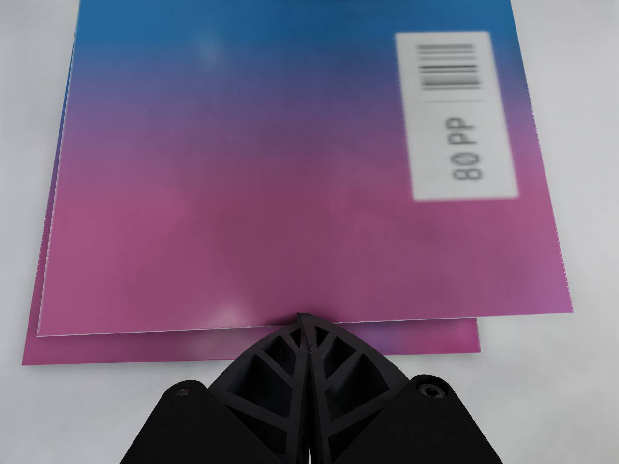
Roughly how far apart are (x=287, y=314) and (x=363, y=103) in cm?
9.2

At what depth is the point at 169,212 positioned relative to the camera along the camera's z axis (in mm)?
121

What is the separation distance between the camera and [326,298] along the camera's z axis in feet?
0.380

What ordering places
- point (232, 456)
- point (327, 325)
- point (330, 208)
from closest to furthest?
1. point (232, 456)
2. point (327, 325)
3. point (330, 208)

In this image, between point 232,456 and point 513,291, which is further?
point 513,291

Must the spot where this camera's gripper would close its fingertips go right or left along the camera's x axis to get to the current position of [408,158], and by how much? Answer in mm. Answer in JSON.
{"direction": "right", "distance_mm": 40}

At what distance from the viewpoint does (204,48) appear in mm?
136

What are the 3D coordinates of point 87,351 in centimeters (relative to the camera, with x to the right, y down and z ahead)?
(-9.4, 5.0, 13.3)

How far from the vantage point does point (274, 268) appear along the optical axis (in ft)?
0.386

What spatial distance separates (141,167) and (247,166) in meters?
0.042

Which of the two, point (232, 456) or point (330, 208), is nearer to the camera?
point (232, 456)

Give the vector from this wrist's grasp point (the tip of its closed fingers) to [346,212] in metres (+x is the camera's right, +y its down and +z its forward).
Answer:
(0.014, -0.044, 0.002)

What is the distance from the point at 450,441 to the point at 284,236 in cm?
8.5

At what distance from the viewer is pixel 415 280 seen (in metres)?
0.118

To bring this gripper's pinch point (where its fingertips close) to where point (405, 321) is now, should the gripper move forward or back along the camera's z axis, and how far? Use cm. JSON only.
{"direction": "forward", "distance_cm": 1.8}

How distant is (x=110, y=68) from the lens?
0.436 ft

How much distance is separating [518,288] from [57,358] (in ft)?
0.616

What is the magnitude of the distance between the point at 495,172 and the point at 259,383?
118 mm

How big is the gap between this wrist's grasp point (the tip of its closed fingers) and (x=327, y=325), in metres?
0.020

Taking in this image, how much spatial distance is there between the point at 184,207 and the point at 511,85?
14.7cm

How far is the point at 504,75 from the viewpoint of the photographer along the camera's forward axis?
0.137m

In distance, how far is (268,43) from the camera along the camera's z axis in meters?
0.137

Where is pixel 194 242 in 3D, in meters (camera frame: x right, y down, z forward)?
(-0.044, 0.004, 0.119)

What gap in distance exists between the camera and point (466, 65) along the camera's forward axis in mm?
137

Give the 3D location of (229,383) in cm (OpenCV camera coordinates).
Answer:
(-1.8, 3.4, 7.0)

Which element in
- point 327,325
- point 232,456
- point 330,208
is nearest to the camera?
point 232,456
